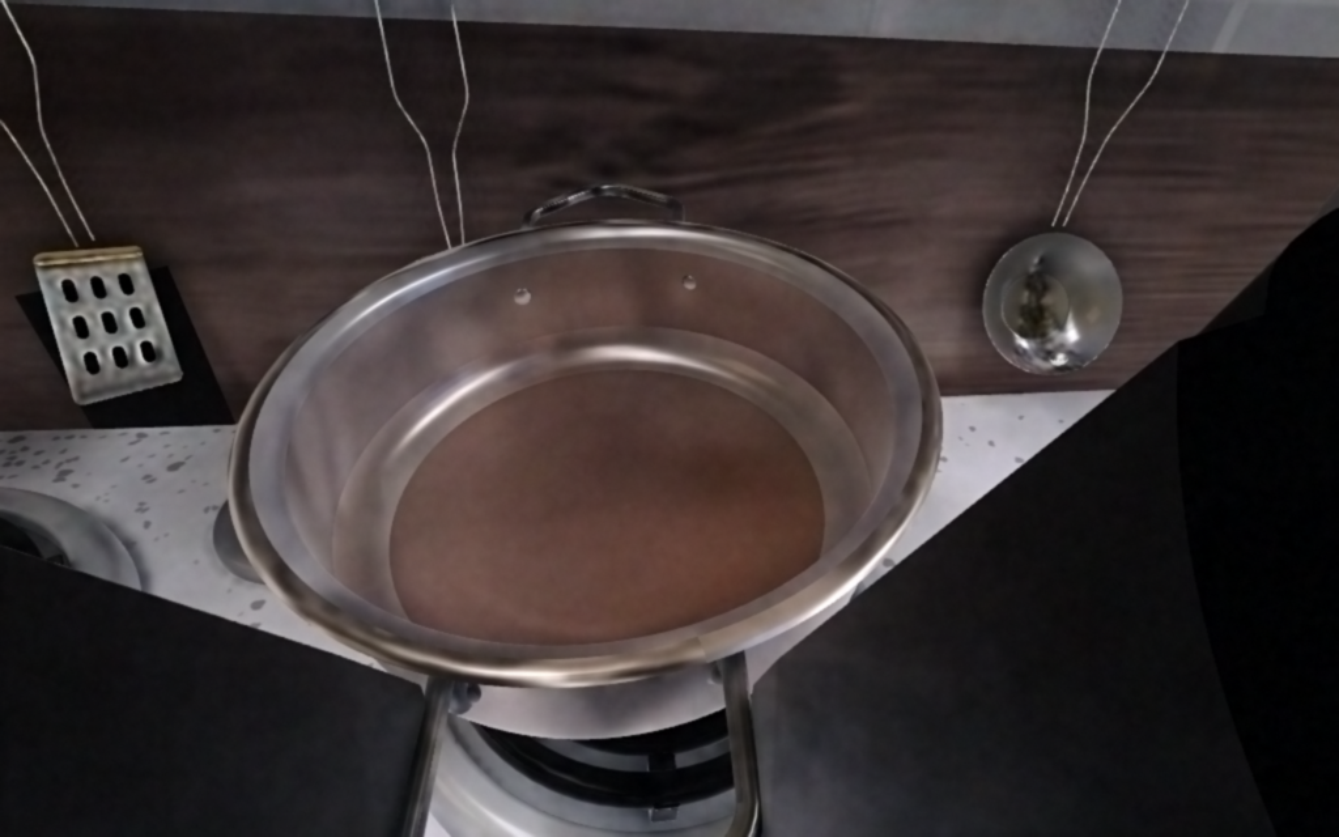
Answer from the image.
Would the silver hanging soup ladle @ (1032, 300) make it through a 3cm-wide passage? Write 1 for yes and 0 for no. Answer: 0
How long is the hanging slotted spatula from one end to the other (centimeters)? Answer: 4.2cm.
Of the silver hanging soup ladle @ (1032, 300) and the hanging slotted spatula, which has the smaller depth? Answer: The hanging slotted spatula.
Distance of the hanging slotted spatula @ (84, 267) relative to the silver metal pot @ (744, 444) (centimeters)? Answer: 19.9cm.
